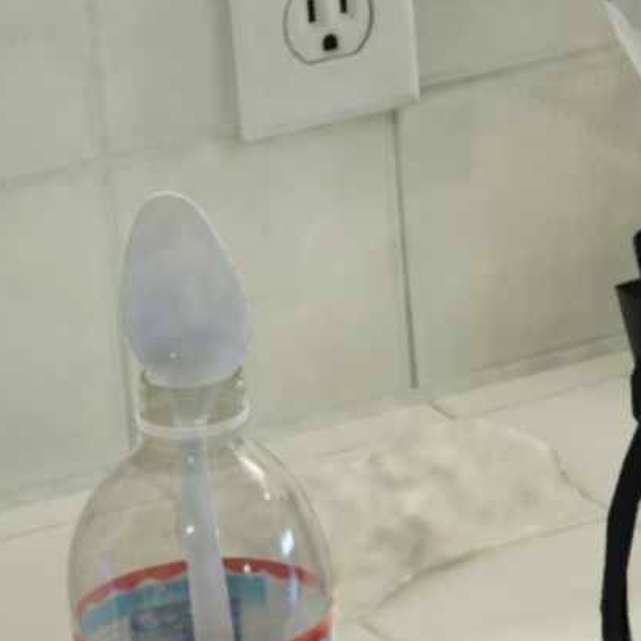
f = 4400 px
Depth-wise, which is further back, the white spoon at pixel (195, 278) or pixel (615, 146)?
Pixel (615, 146)
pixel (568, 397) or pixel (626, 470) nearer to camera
Pixel (626, 470)
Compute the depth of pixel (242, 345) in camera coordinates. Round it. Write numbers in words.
Three feet
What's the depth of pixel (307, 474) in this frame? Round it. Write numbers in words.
Five feet
